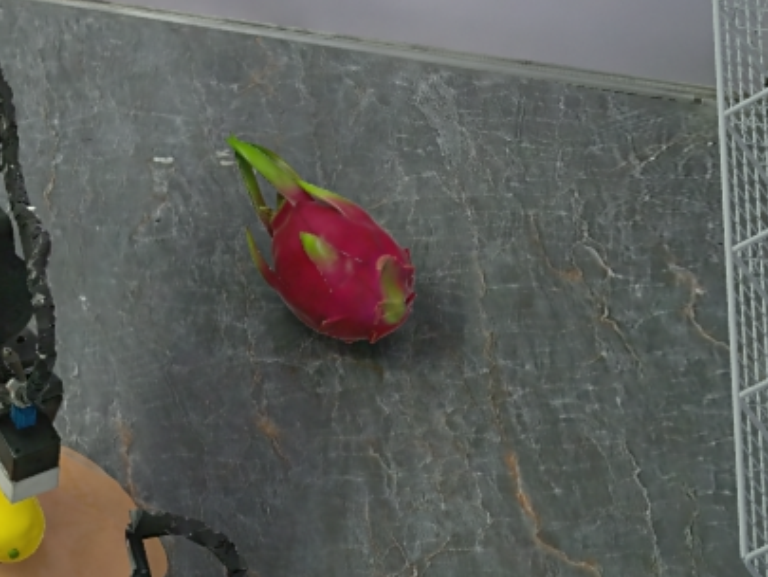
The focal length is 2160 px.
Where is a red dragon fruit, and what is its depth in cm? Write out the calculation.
Pixel: (327, 272)
Edges: (267, 283), (342, 197)
Size in pixels = √((342 − 267)² + (283 − 197)²) = 114 px
Real size ≈ 8.1 cm
Distance = focal length × real size ÷ size in pixels = 2160 × 8.1 ÷ 114 = 153.5 cm
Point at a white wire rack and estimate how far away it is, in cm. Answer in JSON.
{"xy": [723, 122], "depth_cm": 127.8}
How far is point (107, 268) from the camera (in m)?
1.59
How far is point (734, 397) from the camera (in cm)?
113.4
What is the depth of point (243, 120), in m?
1.71
